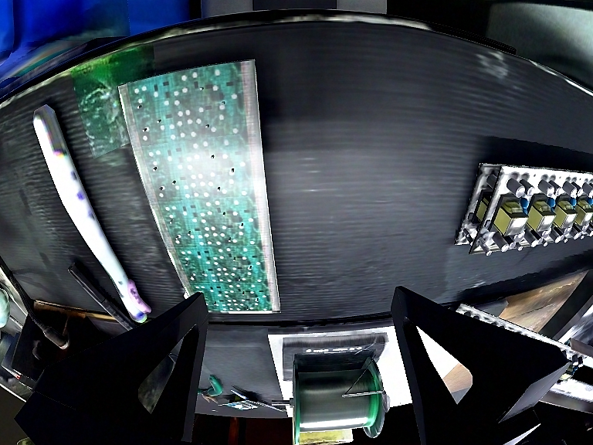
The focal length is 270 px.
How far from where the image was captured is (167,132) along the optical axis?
0.383 feet

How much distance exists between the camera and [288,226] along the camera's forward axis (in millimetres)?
175

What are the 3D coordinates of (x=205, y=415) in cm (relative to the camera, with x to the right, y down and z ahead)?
(-28.4, 59.9, 66.4)

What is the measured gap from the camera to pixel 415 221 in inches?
6.93

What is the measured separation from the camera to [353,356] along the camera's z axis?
0.26 meters

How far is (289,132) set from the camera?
0.14m

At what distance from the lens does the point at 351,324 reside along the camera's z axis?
0.25 meters

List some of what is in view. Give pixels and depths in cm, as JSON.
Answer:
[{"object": "dark grey marker pen", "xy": [109, 307], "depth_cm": 21.5}, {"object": "solder wire reel", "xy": [340, 385], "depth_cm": 22.8}, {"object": "white circuit board strip", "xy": [538, 209], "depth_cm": 13.1}, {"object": "small circuit board", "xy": [241, 403], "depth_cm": 35.8}, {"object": "white rod", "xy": [65, 169], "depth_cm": 12.6}]

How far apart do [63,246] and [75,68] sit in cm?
15.9

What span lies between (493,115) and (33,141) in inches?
12.29

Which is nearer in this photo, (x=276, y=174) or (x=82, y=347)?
(x=276, y=174)

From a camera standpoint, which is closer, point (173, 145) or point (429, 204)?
point (173, 145)

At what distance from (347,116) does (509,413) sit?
5.58 inches

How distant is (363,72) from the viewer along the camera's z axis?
0.392 feet

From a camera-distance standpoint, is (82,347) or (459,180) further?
(82,347)

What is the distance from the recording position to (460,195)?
164 millimetres

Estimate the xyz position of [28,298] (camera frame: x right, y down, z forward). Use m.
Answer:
(-0.382, 0.108, 0.240)

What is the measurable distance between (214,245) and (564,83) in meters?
0.27
